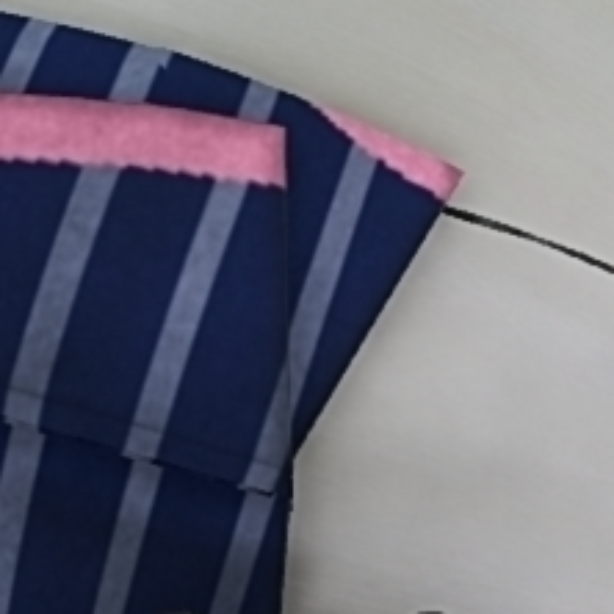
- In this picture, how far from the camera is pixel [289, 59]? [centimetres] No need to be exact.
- Roughly 16 centimetres.
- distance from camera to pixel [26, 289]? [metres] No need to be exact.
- The camera is 0.13 metres from pixel [26, 289].
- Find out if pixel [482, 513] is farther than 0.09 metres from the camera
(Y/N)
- Y
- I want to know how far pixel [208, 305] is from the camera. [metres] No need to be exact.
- Close to 0.14 metres.
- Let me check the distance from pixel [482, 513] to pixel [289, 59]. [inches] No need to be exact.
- Estimated: 5 inches.
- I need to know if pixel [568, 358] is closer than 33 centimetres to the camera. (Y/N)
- Y
